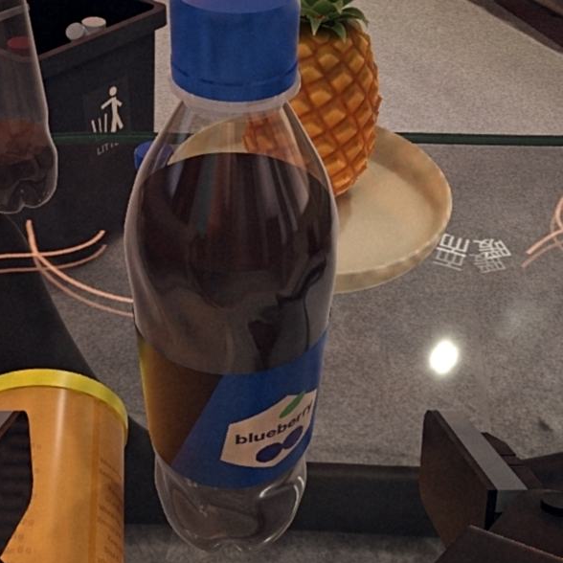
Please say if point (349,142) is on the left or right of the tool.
Right.
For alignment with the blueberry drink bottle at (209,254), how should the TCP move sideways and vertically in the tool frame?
0.5 centimeters to the left, 3.8 centimeters up.
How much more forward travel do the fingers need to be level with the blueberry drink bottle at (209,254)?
2.8 centimeters.
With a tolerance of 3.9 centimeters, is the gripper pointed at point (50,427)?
Nope.
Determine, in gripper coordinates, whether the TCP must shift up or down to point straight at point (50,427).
Down.
